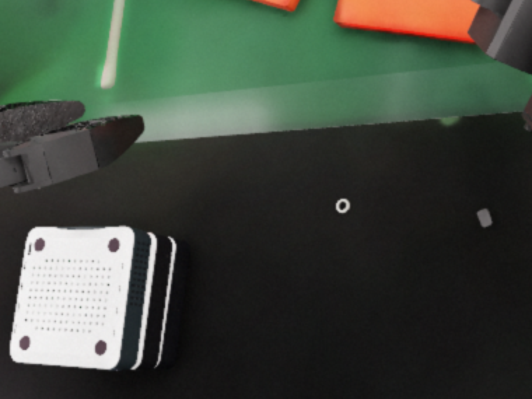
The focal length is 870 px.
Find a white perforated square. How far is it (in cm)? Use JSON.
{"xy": [38, 345], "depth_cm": 63.5}
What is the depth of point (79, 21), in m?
0.812
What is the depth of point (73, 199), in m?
0.759
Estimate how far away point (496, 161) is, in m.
0.610
